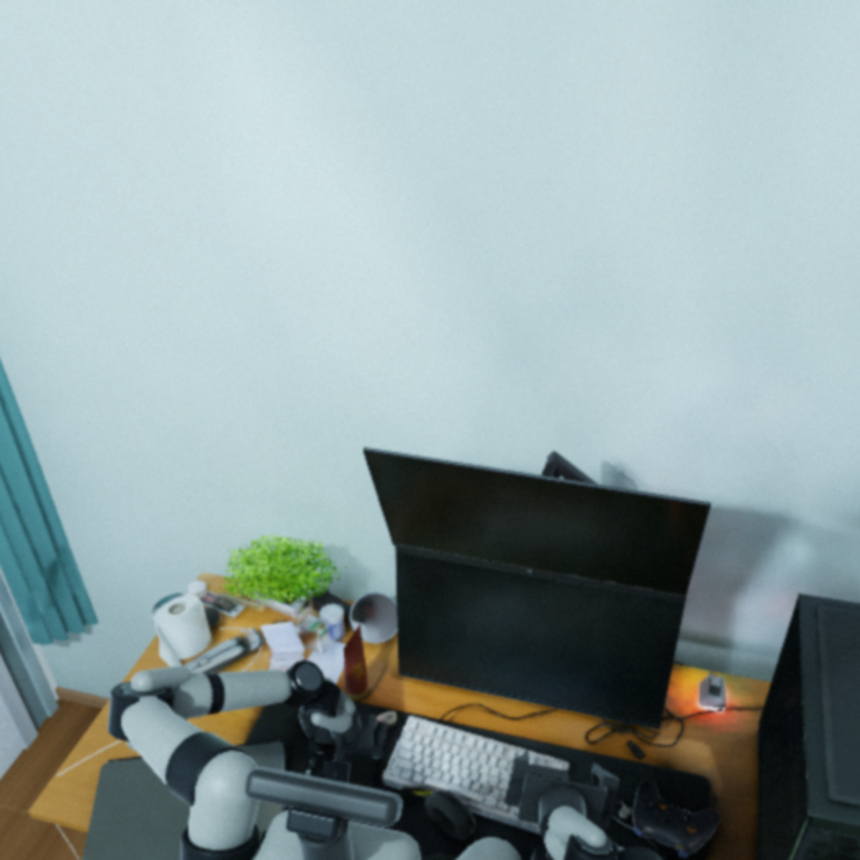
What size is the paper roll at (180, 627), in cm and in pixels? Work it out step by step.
Physical span ~ 13.6 cm
Endpoints: (172, 594), (188, 656)
Span in pixels = sqrt((188 - 172)**2 + (656 - 594)**2) = 64 px
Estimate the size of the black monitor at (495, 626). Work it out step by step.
Physical span ~ 52.8 cm
Endpoints: (396, 606), (673, 662)
Span in pixels = sqrt((673 - 396)**2 + (662 - 606)**2) = 283 px
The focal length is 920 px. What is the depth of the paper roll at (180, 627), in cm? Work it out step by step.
Depth = focal length * physical span / span in pixels = 920 * 13.6 / 64 = 195.5 cm
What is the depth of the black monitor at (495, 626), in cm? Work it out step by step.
Depth = focal length * physical span / span in pixels = 920 * 52.8 / 283 = 171.6 cm
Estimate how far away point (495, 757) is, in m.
1.702
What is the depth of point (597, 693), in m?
1.771
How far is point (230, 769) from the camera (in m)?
1.110
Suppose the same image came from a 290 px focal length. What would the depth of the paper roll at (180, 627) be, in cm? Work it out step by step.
Depth = focal length * physical span / span in pixels = 290 * 13.6 / 64 = 61.6 cm
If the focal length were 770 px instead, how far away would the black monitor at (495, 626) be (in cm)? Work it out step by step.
Depth = focal length * physical span / span in pixels = 770 * 52.8 / 283 = 143.7 cm
